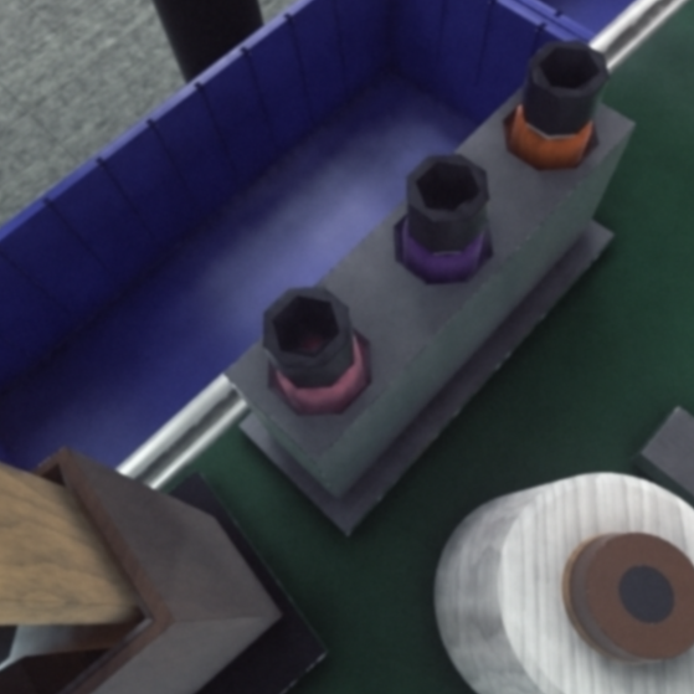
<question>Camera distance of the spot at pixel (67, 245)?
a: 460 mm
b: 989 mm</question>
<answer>a</answer>
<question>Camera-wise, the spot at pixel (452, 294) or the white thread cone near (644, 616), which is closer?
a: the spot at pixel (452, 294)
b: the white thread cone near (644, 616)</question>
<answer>b</answer>
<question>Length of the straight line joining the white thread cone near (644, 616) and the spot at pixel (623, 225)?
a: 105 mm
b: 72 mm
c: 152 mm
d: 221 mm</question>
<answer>d</answer>
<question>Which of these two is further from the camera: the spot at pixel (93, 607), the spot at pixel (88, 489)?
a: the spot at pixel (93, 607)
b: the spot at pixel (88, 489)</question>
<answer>b</answer>
